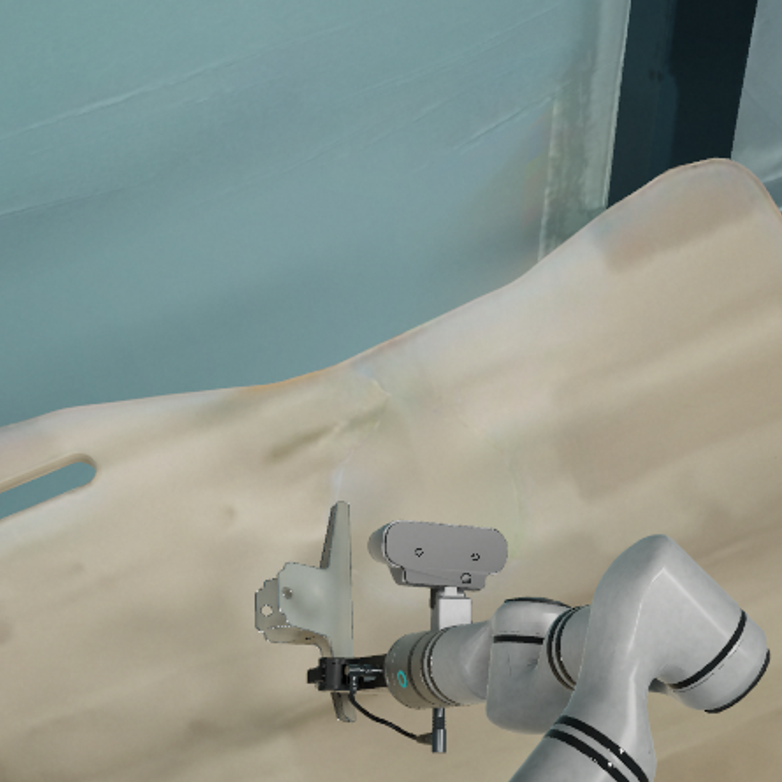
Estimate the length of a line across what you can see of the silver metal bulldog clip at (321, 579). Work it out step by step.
Actual size ≈ 6.3 cm
Edges: (270, 579), (351, 579)
Size in the image = 351 - 270 = 81 px
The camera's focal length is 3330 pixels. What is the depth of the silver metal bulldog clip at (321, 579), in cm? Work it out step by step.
Depth = focal length × actual size / size in the image = 3330 × 6.3 / 81 = 259.0 cm
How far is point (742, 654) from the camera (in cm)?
206.1
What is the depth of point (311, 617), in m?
2.56
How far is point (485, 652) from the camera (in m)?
2.31
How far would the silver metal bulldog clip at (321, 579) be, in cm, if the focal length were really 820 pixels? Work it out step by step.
Depth = focal length × actual size / size in the image = 820 × 6.3 / 81 = 63.8 cm
